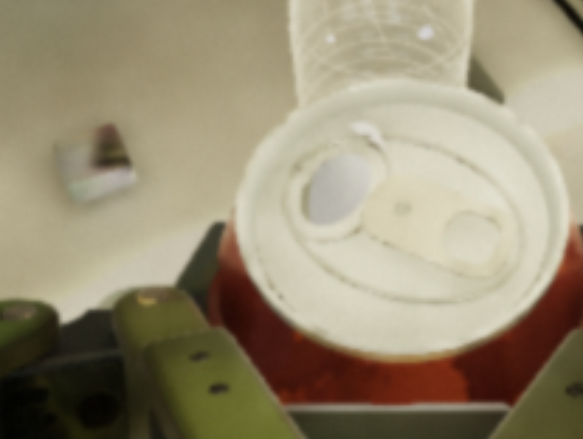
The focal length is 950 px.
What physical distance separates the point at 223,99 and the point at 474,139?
32.7cm

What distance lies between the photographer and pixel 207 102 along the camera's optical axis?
0.481 meters

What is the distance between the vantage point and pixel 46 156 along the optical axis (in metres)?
0.467

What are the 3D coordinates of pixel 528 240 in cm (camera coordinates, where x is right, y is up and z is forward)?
(3.8, -0.3, 15.1)

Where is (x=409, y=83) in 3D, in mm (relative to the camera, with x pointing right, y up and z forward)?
(21, 24, 167)

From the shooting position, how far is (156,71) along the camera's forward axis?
1.627 ft

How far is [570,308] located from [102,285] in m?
0.296

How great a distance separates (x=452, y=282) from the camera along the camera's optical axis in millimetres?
149

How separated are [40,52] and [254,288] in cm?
39.1

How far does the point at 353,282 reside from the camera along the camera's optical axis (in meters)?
0.149

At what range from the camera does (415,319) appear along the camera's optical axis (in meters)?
0.146

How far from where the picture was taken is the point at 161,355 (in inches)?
4.81

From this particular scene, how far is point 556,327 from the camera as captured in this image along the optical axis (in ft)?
0.495
